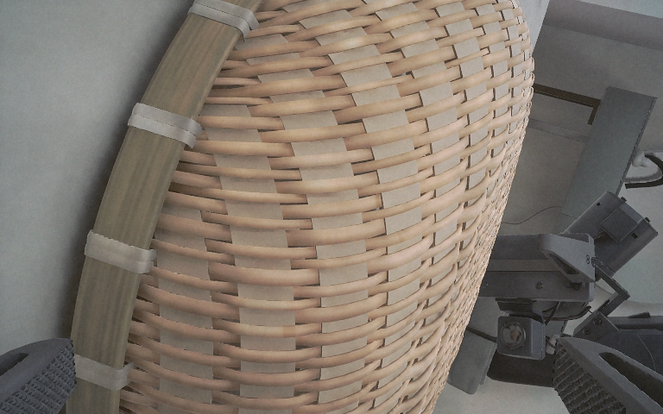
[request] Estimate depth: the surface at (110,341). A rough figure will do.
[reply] Approx. 0.15 metres
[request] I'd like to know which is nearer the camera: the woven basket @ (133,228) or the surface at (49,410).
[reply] The surface at (49,410)
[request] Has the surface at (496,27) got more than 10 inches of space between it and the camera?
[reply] No
